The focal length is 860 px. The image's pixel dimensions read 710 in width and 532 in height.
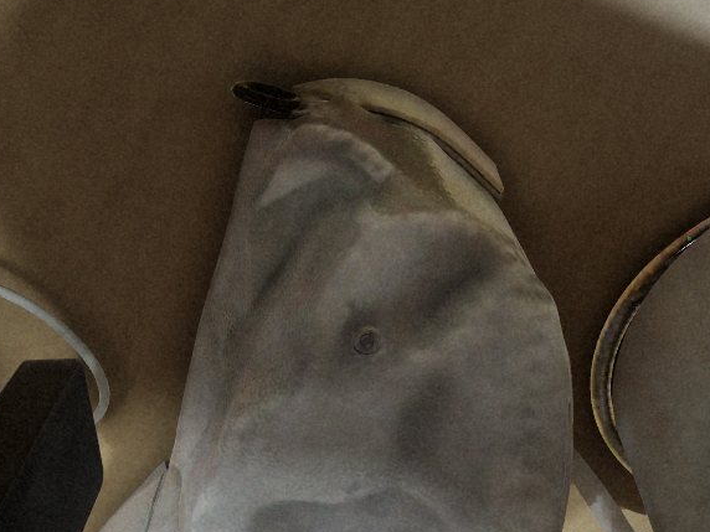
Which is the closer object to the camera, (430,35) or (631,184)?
(430,35)

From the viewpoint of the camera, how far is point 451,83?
22.2cm

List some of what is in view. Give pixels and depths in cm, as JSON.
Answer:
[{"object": "off-white cap", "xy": [390, 262], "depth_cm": 18.8}]

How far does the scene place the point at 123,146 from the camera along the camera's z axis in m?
0.232

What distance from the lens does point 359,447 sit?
195 mm

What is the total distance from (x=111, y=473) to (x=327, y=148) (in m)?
0.166

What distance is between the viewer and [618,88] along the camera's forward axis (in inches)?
8.81

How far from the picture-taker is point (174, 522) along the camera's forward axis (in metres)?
0.272

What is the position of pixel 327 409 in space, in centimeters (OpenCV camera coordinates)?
(-0.6, 3.1, 19.0)

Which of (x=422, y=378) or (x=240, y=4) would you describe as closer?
(x=422, y=378)

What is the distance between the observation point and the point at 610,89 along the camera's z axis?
224 mm

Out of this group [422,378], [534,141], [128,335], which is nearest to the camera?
[422,378]

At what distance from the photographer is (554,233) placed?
0.250 meters

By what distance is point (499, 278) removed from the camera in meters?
0.195

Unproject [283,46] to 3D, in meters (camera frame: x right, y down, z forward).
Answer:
(-0.018, -0.055, 0.216)

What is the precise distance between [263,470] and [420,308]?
50 mm

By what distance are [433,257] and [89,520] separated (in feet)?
0.640

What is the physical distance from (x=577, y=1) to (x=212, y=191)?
0.109 metres
